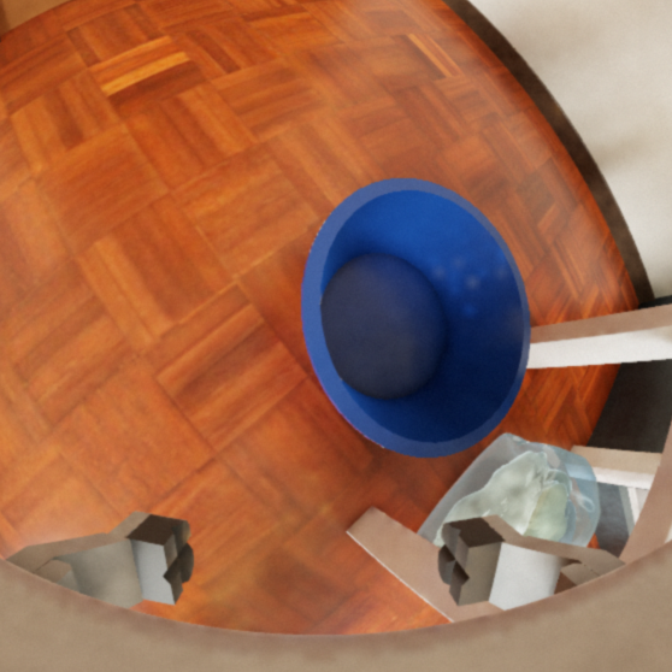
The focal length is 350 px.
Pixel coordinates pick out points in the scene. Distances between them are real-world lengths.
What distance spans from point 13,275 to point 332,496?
42.8 cm

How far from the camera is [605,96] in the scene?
0.51m

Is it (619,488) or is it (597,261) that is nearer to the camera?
(619,488)

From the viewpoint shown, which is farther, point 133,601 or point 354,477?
point 354,477

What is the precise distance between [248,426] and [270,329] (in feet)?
0.34

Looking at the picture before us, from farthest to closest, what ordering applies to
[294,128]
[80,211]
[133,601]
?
[294,128]
[80,211]
[133,601]

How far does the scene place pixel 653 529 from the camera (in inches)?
5.60

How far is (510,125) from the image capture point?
58.4 cm

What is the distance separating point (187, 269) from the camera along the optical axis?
13.18 inches

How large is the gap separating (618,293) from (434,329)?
2.137 feet

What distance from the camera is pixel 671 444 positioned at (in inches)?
6.98

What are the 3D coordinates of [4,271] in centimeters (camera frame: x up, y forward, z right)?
(6.7, 25.3, -35.2)

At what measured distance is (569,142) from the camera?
65.9 cm

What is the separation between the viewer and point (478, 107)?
0.55 metres

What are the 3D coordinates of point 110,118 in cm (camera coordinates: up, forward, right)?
(26.0, 30.7, -27.1)

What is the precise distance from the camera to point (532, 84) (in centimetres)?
62.2

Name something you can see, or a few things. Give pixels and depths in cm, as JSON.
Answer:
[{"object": "basin", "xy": [429, 354], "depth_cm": 42.8}]

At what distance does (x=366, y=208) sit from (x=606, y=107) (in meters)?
0.76
